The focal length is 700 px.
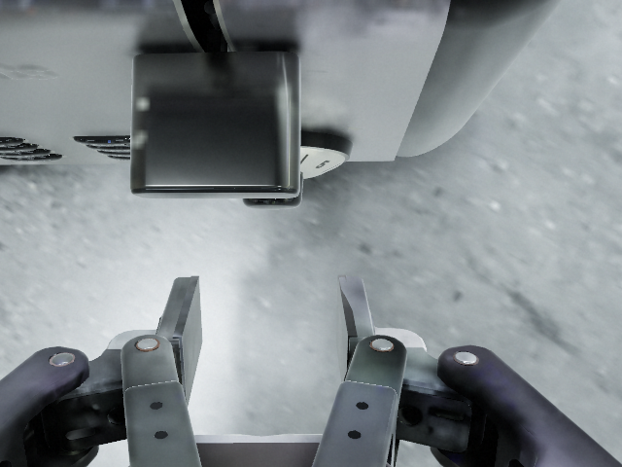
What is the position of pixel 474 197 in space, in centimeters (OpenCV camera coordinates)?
(6.3, -1.4, 27.4)

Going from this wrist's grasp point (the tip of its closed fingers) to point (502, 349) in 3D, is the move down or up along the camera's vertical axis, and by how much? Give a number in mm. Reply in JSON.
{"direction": "down", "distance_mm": 23}

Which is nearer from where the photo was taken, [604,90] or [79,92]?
[79,92]

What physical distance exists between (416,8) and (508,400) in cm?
8.0

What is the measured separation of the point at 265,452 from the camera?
0.432ft

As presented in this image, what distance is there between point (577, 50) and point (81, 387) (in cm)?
22.2

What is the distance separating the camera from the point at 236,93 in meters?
0.127

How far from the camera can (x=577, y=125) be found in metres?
0.273

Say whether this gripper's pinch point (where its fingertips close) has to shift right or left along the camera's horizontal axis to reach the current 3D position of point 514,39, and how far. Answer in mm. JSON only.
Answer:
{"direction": "right", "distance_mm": 53}

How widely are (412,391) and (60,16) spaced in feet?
0.348

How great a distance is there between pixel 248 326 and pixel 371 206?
6.8 centimetres

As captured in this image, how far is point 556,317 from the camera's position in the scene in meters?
0.270

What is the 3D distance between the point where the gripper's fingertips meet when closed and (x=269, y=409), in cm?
7.9

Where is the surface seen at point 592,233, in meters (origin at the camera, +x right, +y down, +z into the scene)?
(0.107, 0.000, 0.271)

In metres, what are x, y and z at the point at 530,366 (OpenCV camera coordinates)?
(0.083, 0.050, 0.269)

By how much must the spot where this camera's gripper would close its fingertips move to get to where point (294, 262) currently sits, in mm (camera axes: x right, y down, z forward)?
(6, -10, 66)

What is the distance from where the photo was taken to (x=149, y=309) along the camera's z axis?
0.279m

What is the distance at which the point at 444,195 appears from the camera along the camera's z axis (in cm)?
27.5

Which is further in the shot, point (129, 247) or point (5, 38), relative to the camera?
point (129, 247)

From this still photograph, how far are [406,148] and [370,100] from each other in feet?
0.251

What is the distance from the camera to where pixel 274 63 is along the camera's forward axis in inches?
5.01

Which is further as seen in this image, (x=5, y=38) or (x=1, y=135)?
(x=1, y=135)

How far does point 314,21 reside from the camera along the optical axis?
0.119 meters

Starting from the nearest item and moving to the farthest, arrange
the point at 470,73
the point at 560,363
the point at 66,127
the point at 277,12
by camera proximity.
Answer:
the point at 277,12 → the point at 470,73 → the point at 66,127 → the point at 560,363

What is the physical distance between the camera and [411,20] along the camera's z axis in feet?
0.390

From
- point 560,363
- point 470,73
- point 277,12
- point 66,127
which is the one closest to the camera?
point 277,12

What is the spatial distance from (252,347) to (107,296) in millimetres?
62
